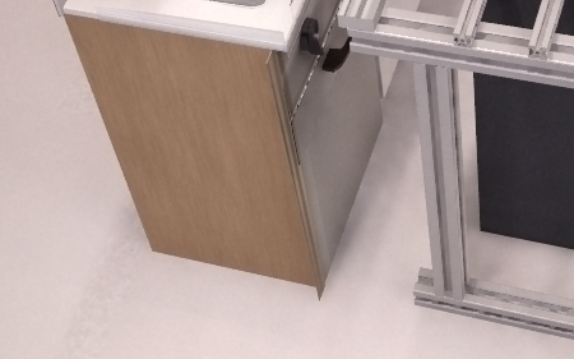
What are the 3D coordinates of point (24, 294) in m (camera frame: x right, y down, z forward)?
(-0.382, 0.167, 2.104)

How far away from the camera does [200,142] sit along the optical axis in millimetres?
1835

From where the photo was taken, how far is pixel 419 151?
7.092 ft

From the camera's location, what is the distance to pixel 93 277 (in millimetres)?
2106

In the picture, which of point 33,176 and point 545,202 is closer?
point 545,202

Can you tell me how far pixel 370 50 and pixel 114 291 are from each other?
2.237 ft

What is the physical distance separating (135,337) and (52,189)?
1.008 feet

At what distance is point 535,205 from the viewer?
196.7 centimetres

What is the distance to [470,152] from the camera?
2.15 m

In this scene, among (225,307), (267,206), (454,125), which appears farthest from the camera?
(225,307)

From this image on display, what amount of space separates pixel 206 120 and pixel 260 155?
0.273 ft

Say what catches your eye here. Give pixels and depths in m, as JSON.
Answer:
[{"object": "oven knob", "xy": [311, 41], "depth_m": 1.718}, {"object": "oven door", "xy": [308, 105], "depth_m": 1.791}]

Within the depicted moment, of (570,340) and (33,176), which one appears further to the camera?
(33,176)

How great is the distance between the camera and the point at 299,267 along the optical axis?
6.615 feet

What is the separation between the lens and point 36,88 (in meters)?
2.34

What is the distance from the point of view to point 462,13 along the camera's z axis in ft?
5.01

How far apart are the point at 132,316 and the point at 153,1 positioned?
0.56 m

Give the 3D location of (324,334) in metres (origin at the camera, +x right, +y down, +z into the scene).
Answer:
(0.052, 0.213, 2.000)
